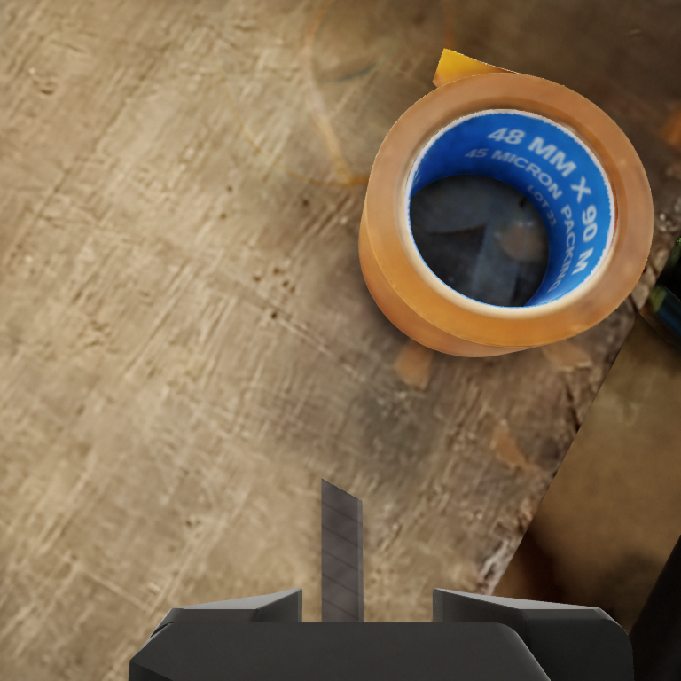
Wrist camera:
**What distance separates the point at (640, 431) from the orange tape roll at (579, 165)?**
The vector from the point at (640, 431) to the orange tape roll at (579, 165) has a length of 405 millimeters.

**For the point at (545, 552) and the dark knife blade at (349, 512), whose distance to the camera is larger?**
Of the point at (545, 552) and the dark knife blade at (349, 512), the camera is farther from the point at (545, 552).

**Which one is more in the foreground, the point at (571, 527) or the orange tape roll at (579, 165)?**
Measured from the camera, the closer of the point at (571, 527) and the orange tape roll at (579, 165) is the orange tape roll at (579, 165).

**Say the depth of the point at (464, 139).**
Looking through the camera, the point at (464, 139) is about 177 millimeters away.

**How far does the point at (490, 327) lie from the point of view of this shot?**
The distance between the lens and the point at (490, 327) is 156 millimeters.

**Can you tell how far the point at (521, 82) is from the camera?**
The photo places the point at (521, 82) at a depth of 165 millimeters.

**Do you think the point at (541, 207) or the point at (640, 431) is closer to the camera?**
Between the point at (541, 207) and the point at (640, 431), the lens is nearest to the point at (541, 207).

